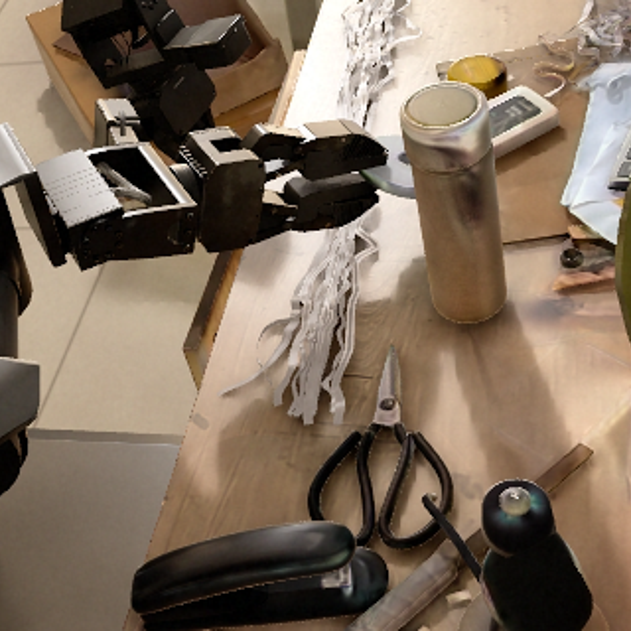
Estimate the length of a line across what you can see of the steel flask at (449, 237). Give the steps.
Real size ≈ 5.9 cm
Opposite edges: (422, 241), (500, 230)
Size in pixels = √((500 − 422)² + (241 − 230)²) = 79 px
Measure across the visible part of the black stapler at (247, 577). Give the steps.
Real size ≈ 17.1 cm
Opposite edges: (130, 590), (386, 562)
Size in pixels = √((386 − 130)² + (590 − 562)²) = 258 px
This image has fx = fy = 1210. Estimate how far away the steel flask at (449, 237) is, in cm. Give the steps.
Depth = focal length × real size ÷ size in pixels = 1210 × 5.9 ÷ 79 = 90.4 cm
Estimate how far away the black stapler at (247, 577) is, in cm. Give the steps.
Depth = focal length × real size ÷ size in pixels = 1210 × 17.1 ÷ 258 = 80.2 cm
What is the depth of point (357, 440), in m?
0.89
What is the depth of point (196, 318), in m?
1.11
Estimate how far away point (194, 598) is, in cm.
78.5
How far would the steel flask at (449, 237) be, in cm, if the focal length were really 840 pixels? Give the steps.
Depth = focal length × real size ÷ size in pixels = 840 × 5.9 ÷ 79 = 62.7 cm
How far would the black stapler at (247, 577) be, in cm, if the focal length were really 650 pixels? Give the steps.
Depth = focal length × real size ÷ size in pixels = 650 × 17.1 ÷ 258 = 43.1 cm
